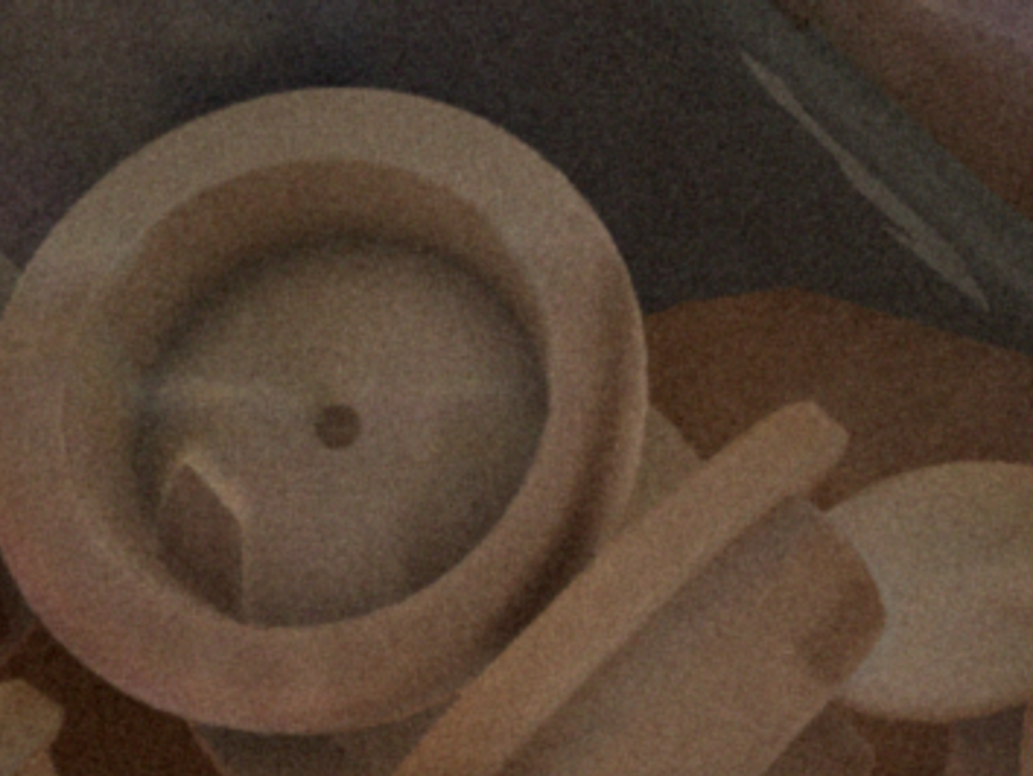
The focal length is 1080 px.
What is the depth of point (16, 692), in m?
0.098
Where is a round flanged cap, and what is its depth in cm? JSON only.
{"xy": [293, 331], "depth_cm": 14.9}
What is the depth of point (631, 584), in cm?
9.5
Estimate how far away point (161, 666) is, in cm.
11.7
